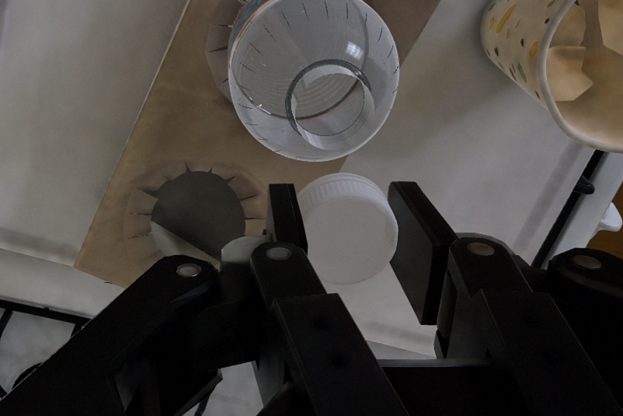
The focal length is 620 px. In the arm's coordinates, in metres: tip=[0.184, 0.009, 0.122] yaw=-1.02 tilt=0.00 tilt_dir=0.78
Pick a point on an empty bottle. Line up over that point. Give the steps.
Empty bottle: pixel (297, 96)
Spot straight below the gripper: (313, 152)
Offset right in the image ≈ -0.008 m
Offset up in the image ≈ 0.025 m
Image right, in the arm's axes = (cos(yaw), sin(yaw)) = (cos(-1.02), sin(-1.02)) = (0.523, -0.852)
Image up, in the arm's axes = (-sin(yaw), cos(yaw)) = (0.852, 0.523)
Move = offset right × image right + offset up × image up = -0.008 × (0.523, -0.852) + 0.025 × (0.852, 0.523) = (0.017, 0.020) m
Goal = tip + move = (0.184, 0.009) + (0.017, 0.020) = (0.201, 0.029) m
Distance to move = √(0.017² + 0.020²) = 0.026 m
Already lined up (within 0.02 m)? 0.026 ≥ 0.02, so no
